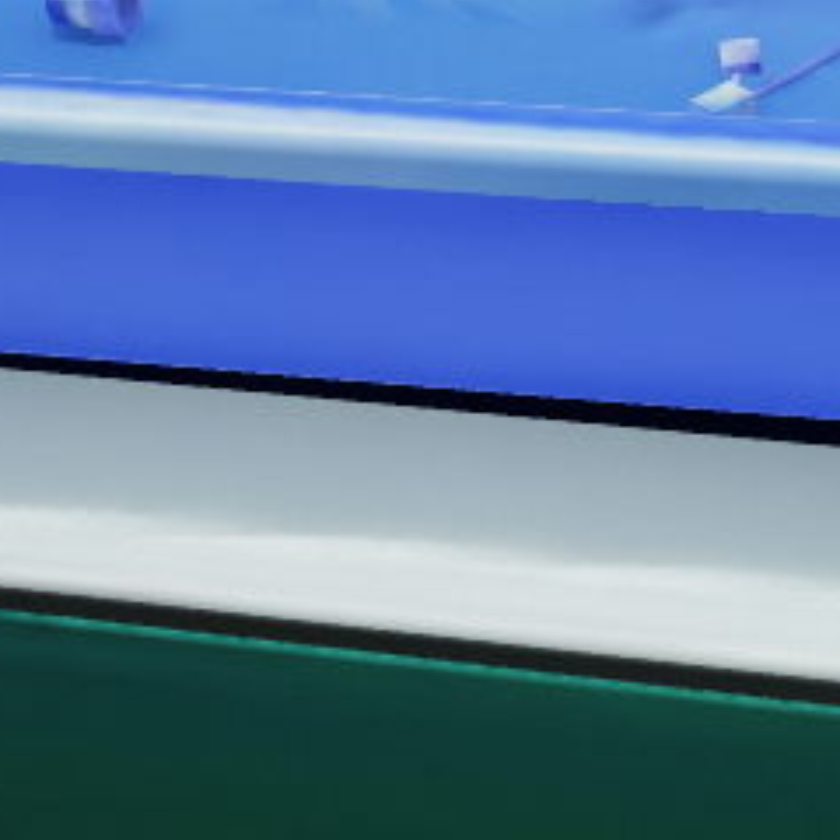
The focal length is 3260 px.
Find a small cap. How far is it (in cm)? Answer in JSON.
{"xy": [64, 1], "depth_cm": 49.1}
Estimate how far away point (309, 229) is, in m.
0.392
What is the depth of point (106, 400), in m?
0.414
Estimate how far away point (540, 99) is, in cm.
46.7
